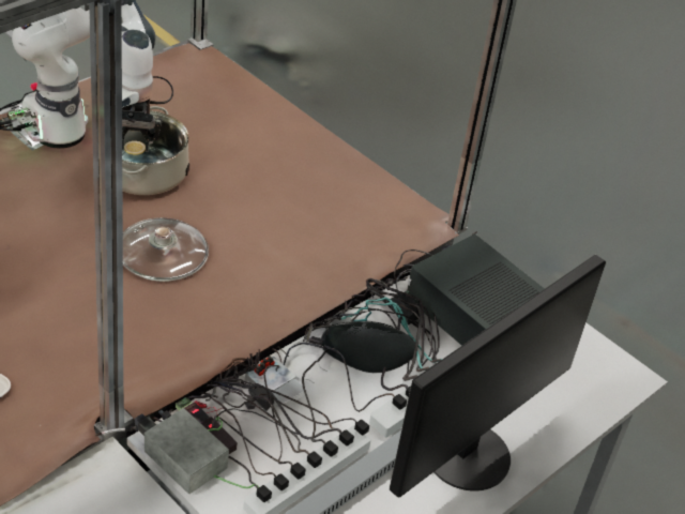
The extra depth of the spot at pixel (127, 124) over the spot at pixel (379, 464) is 0.5 m.
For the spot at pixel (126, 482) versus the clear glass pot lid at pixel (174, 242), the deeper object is the clear glass pot lid at pixel (174, 242).
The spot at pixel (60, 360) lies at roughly 3.0 m from the camera.
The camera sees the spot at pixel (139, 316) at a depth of 3.1 m.
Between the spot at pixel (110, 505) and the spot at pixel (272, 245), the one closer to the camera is the spot at pixel (110, 505).
